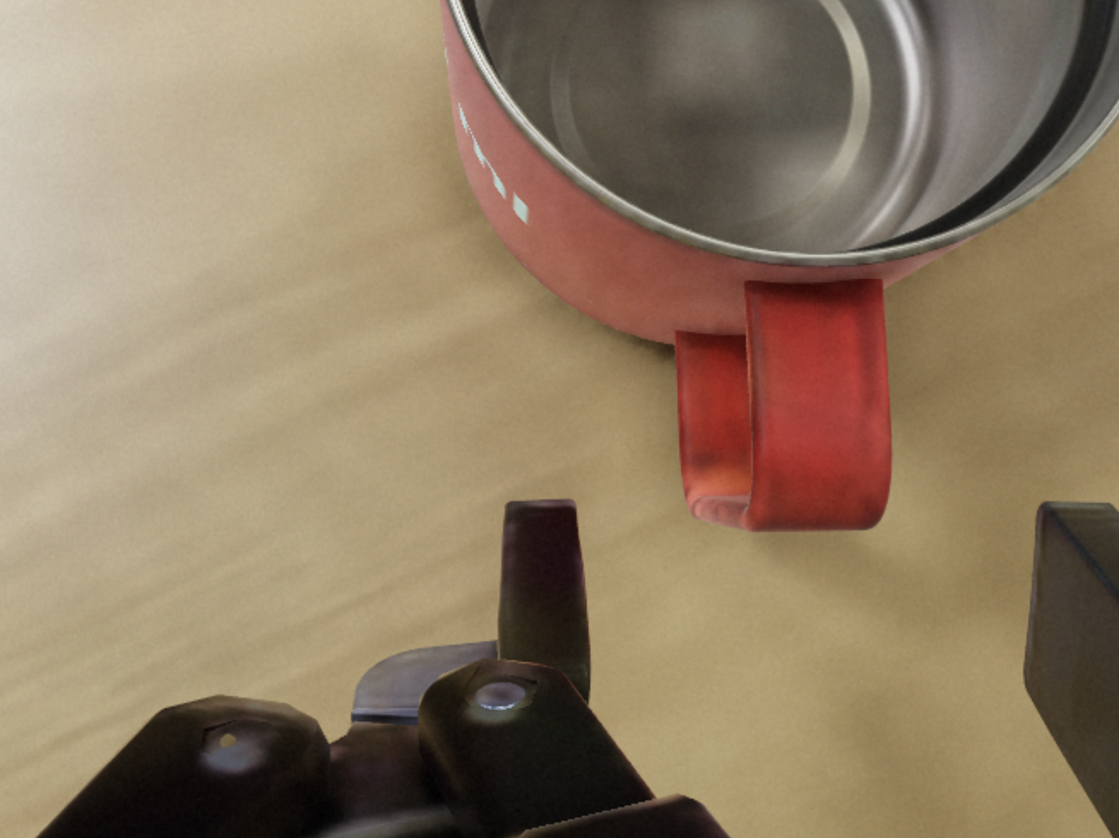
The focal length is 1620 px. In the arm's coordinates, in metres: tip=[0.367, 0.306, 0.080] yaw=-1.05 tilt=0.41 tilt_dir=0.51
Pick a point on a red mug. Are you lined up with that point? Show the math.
Red mug: at (668, 0)
Where the gripper would land: (690, 552)
Gap right in the image ≈ -0.004 m
Gap up in the image ≈ 0.089 m
Image right, in the arm's axes = (cos(yaw), sin(yaw)) = (cos(-1.05), sin(-1.05)) = (0.498, -0.867)
Image up, in the arm's axes = (-sin(yaw), cos(yaw)) = (0.867, 0.498)
Move = gap right × image right + gap up × image up = -0.004 × (0.498, -0.867) + 0.089 × (0.867, 0.498) = (0.075, 0.048) m
Goal = tip + move = (0.367, 0.306) + (0.075, 0.048) = (0.442, 0.354) m
Distance to move = √(0.075² + 0.048²) = 0.089 m
Lined up (within 0.02 m)? 0.089 ≥ 0.02, so no
